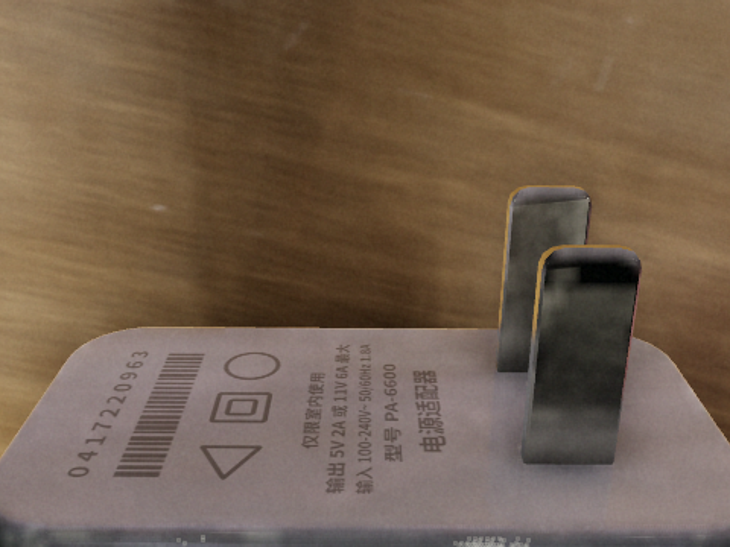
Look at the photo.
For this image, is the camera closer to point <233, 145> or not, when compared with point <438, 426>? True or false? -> false
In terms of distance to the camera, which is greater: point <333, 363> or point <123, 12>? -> point <123, 12>
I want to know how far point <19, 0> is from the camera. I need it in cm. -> approximately 9.0 cm
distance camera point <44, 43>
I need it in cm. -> approximately 9.2 cm
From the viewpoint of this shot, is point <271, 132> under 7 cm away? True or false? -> false
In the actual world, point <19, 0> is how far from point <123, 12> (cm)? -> approximately 1.1 cm
